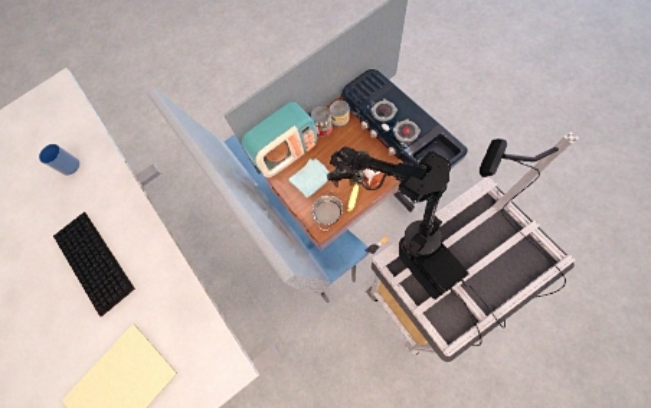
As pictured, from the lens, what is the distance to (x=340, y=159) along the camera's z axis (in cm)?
89.0

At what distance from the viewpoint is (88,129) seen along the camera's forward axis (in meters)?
1.290

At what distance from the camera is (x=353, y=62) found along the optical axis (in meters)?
1.194

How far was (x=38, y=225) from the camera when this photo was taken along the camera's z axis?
1.147 m

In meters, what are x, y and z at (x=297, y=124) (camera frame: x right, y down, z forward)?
(-0.086, -0.245, 1.058)

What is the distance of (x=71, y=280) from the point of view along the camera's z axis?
105.9 centimetres

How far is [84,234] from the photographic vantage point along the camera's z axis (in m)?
1.098

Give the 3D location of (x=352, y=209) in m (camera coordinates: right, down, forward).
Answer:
(0.088, 0.020, 1.102)

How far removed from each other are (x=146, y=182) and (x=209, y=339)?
54.83 inches

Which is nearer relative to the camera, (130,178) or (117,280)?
(117,280)

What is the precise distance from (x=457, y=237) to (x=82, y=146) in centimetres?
138.6

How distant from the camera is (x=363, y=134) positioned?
1206mm

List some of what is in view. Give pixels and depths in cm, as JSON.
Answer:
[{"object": "black toy stove", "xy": [402, 120], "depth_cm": 115.8}, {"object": "light blue napkin", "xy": [307, 175], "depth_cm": 115.4}, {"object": "black keyboard", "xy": [107, 284], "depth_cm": 102.4}, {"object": "blue mug", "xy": [52, 153], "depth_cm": 118.6}, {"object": "silver metal bowl", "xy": [324, 209], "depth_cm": 110.9}]

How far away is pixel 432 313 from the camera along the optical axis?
3.260 feet

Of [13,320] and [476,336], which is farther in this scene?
[13,320]

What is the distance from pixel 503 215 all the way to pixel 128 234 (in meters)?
1.230

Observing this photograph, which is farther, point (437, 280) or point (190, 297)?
point (190, 297)

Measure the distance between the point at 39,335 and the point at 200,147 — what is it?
782 mm
